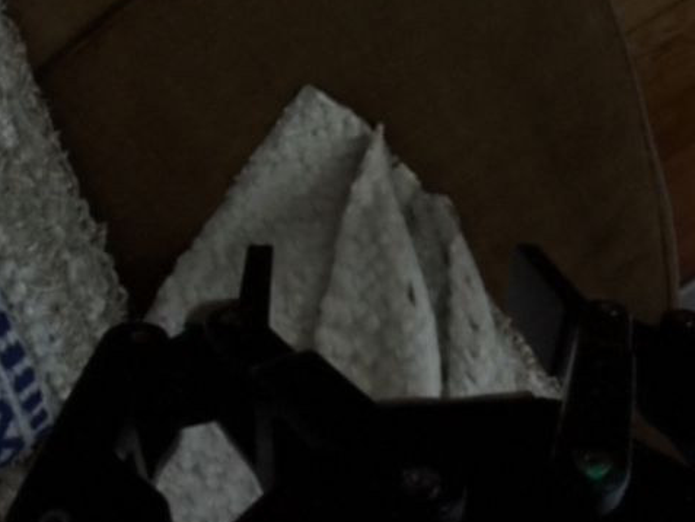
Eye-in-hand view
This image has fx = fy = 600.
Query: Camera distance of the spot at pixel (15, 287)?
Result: About 13.2 inches from the camera.
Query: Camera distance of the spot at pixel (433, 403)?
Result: About 4.0 inches from the camera.
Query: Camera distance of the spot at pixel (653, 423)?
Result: About 5.0 inches from the camera.
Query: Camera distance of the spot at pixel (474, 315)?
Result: About 15.9 inches from the camera.
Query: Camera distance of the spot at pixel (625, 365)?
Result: About 3.9 inches from the camera.
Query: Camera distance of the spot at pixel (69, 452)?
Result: About 3.2 inches from the camera.
